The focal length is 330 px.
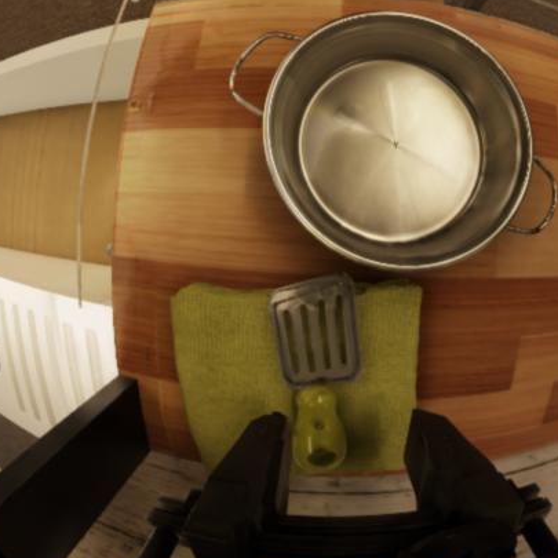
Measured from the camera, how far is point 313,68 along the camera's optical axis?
0.346ft

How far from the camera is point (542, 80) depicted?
0.101m

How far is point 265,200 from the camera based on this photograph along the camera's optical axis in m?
0.132

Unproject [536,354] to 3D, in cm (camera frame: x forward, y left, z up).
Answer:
(12.5, -12.5, -4.6)

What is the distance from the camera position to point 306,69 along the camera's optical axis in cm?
10.3

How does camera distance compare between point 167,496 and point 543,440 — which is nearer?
point 167,496

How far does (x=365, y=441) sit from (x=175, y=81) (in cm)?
18.6

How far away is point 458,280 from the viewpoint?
0.126m

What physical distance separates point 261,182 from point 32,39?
4.202ft

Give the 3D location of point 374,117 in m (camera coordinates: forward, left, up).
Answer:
(0.118, -0.038, 0.066)

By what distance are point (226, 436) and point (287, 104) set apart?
0.467ft

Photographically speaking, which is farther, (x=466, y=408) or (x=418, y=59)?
(x=466, y=408)

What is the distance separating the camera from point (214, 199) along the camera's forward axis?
5.31 inches

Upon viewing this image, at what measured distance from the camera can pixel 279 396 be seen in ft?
0.440

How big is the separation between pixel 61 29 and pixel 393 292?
3.988ft

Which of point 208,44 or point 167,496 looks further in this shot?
point 208,44

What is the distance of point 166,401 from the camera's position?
156mm
